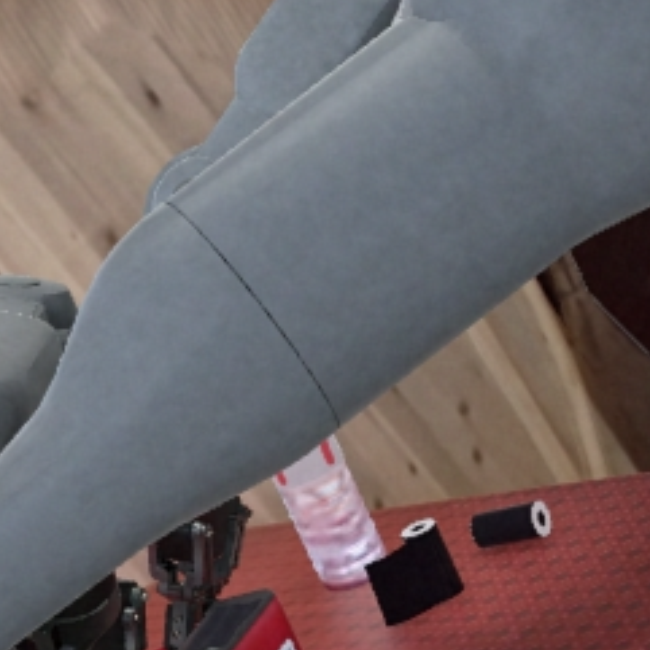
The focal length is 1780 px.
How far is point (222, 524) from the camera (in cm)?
114.1
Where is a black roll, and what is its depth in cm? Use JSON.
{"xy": [416, 589], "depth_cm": 137.0}
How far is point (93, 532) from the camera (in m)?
0.497
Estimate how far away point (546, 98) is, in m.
0.510
